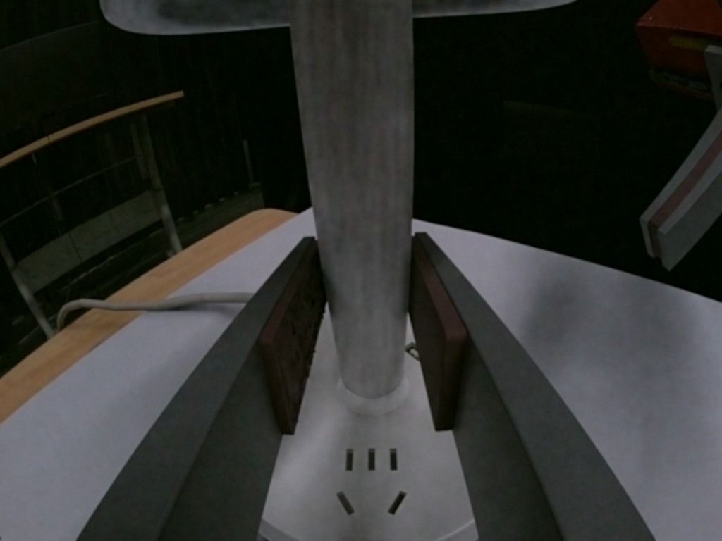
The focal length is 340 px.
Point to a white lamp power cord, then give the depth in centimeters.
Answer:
[123, 307], 20.4 centimeters

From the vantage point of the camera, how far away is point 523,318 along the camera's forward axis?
0.180m

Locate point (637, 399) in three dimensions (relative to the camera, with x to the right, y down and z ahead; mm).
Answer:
(137, 64, 120)

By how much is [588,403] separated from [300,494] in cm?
13.2

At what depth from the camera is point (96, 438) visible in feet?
0.393

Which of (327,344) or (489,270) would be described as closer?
(327,344)

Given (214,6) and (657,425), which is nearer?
(214,6)

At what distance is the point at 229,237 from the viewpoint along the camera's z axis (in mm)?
345

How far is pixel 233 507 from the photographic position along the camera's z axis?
2.9 cm

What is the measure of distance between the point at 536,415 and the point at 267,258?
246 millimetres

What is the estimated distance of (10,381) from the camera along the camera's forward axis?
165 mm

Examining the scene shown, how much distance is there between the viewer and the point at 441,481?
0.259ft

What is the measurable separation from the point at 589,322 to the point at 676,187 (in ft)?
0.380

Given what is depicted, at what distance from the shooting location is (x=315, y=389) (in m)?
0.110

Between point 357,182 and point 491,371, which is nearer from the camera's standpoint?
point 491,371

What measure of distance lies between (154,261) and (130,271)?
13.8 centimetres

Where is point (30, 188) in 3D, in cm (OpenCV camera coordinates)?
(-164.0, -40.8, 107.6)

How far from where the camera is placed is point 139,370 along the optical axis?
160mm
